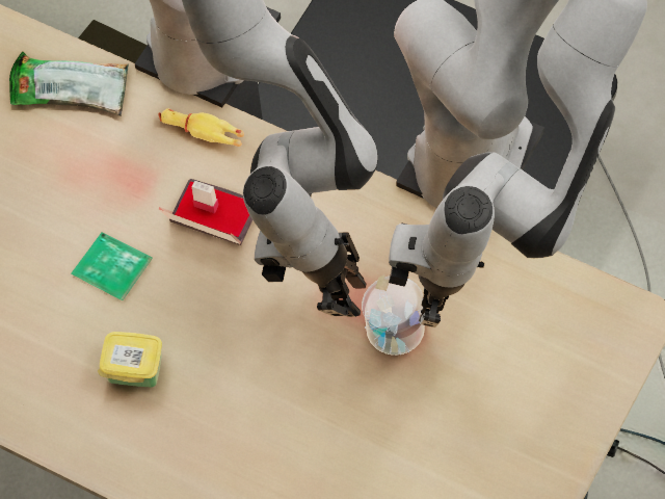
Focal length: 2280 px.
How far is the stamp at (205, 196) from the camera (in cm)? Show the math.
Actual size ≈ 4.6 cm
Opposite edges: (192, 192), (218, 201)
Apparent size = √((218 - 192)² + (201 - 192)²) = 28 px
Distance from the camera = focal length · actual size / apparent size = 2280 · 4.6 / 28 = 374.6 cm
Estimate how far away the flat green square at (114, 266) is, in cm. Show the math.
Actual size ≈ 10.0 cm
Opposite edges: (86, 252), (138, 279)
Apparent size = √((138 - 86)² + (279 - 252)²) = 59 px
Distance from the camera = focal length · actual size / apparent size = 2280 · 10.0 / 59 = 386.4 cm
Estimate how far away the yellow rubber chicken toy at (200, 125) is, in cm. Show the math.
Actual size ≈ 4.3 cm
Opposite edges: (197, 138), (204, 113)
Apparent size = √((204 - 197)² + (138 - 113)²) = 26 px
Distance from the camera = focal length · actual size / apparent size = 2280 · 4.3 / 26 = 377.1 cm
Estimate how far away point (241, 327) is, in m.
3.632
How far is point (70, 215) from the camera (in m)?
3.740
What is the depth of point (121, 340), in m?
3.573
